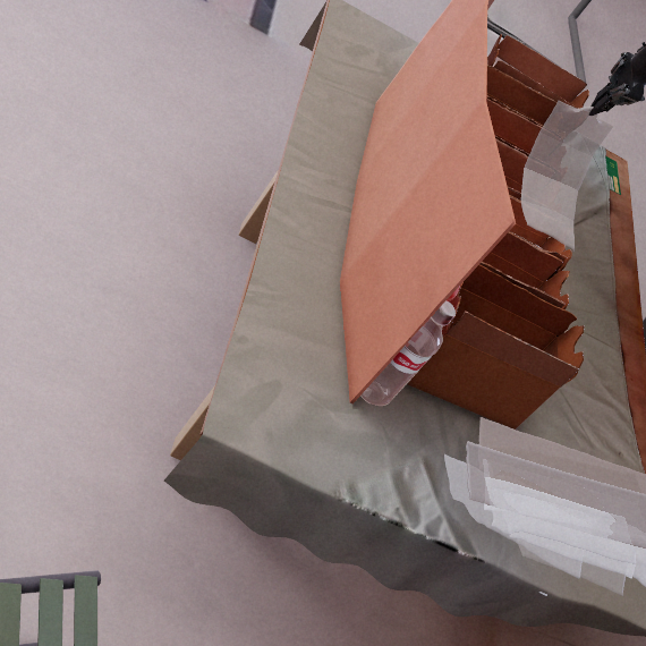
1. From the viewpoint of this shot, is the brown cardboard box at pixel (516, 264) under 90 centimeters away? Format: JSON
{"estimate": false}
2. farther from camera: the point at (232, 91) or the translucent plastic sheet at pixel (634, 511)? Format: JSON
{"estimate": "point at (232, 91)"}
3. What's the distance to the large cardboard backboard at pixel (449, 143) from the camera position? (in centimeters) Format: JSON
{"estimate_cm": 174}
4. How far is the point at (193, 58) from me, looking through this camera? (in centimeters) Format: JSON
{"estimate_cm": 299}
